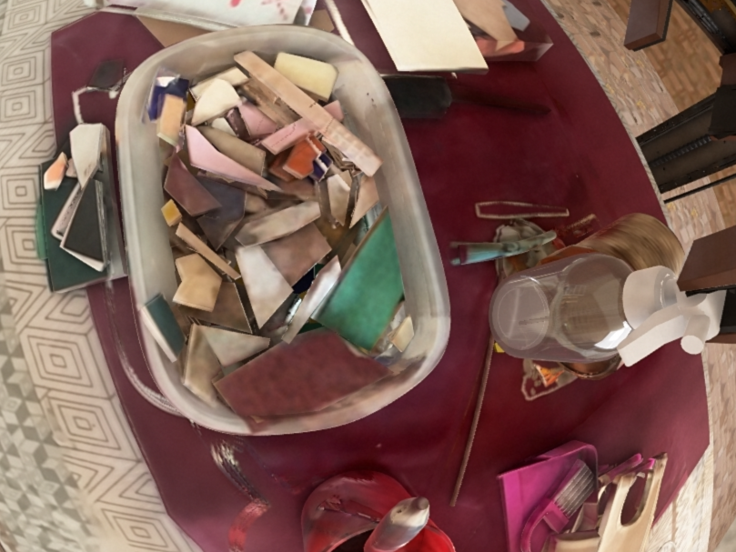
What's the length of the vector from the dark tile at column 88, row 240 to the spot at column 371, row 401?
238 millimeters.
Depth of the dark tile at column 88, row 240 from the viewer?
225 millimeters.
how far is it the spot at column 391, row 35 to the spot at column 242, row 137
156 millimeters.
